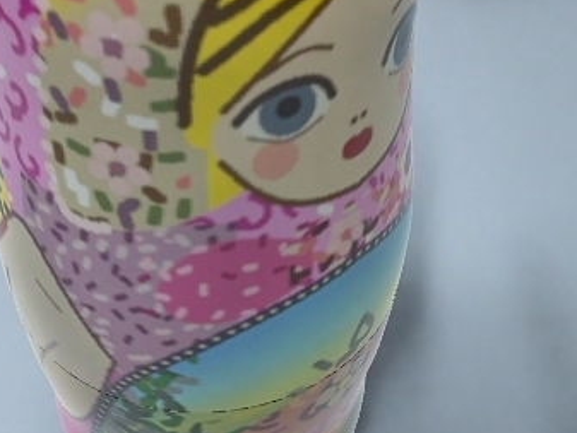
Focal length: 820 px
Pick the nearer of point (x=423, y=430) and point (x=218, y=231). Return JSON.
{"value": "point (x=218, y=231)"}

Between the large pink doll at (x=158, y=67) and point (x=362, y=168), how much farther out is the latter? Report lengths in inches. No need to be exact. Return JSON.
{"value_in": 1}

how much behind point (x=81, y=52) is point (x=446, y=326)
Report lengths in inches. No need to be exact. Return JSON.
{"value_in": 6}

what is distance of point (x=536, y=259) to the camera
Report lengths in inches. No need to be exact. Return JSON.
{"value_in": 10}

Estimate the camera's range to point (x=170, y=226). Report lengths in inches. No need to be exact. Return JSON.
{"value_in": 4}

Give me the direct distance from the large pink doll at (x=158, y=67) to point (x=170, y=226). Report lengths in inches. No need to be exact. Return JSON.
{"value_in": 1}

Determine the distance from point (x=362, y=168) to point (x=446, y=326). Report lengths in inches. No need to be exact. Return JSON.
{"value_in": 5}

